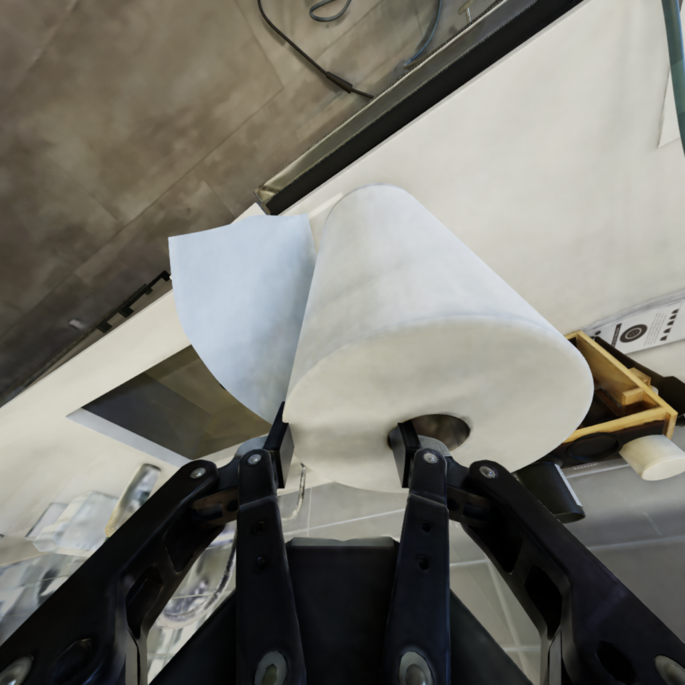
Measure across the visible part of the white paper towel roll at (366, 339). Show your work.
Physical size: about 13.5 cm
Endpoints: (289, 423), (459, 239)
Size in pixels = sqrt((459 - 289)^2 + (423 - 239)^2) = 251 px
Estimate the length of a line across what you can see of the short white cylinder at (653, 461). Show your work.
Physical size: about 7.1 cm
Endpoints: (647, 435), (658, 479)
Size in pixels = sqrt((658 - 647)^2 + (479 - 435)^2) = 45 px
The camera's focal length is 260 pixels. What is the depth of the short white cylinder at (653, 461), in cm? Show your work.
Distance = focal length * physical size / size in pixels = 260 * 7.1 / 45 = 41.0 cm
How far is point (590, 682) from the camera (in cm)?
4.8
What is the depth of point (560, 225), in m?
0.38
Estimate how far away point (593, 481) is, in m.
0.46
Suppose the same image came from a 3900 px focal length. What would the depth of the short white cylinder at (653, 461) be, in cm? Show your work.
Distance = focal length * physical size / size in pixels = 3900 * 7.1 / 45 = 615.3 cm
